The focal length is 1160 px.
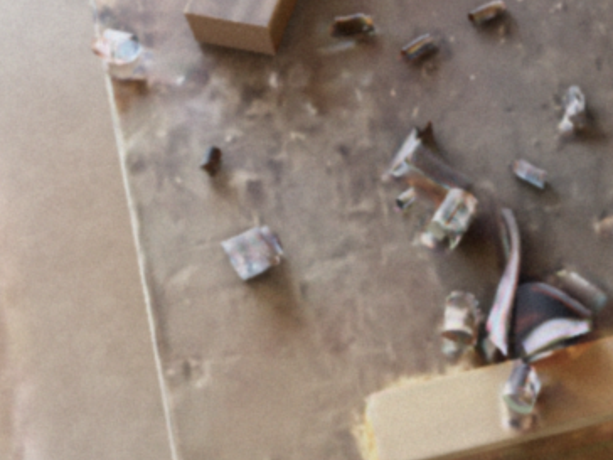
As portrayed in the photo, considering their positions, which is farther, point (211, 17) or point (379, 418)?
point (211, 17)

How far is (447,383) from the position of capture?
65.3cm

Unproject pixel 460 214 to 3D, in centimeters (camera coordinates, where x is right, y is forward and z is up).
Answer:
(9.3, 69.4, 0.9)

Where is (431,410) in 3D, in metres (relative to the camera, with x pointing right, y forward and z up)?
(0.070, 0.646, -0.101)

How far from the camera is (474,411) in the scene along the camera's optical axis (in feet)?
2.102

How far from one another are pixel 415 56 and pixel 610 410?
0.916 feet

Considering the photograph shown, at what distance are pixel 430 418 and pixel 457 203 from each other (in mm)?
135

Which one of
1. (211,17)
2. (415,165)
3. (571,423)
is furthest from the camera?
(211,17)

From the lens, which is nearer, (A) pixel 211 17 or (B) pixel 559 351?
(B) pixel 559 351

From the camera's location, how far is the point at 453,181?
28.53 inches

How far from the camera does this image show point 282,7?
2.610 feet

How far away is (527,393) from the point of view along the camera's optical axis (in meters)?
0.621

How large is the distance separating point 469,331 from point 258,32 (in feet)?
0.849

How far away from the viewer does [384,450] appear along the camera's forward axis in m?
0.639

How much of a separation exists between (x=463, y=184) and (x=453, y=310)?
0.097 meters

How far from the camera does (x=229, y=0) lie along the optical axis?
791 millimetres

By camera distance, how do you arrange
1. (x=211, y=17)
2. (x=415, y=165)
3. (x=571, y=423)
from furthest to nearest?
(x=211, y=17), (x=415, y=165), (x=571, y=423)

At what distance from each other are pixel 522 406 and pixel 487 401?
0.79 inches

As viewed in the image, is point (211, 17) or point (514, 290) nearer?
point (514, 290)

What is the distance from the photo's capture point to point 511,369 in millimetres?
649

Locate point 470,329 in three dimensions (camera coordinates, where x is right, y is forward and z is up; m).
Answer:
(0.094, 0.662, -0.057)

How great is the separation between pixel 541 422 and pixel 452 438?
0.164 ft

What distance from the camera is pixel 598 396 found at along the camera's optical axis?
631mm
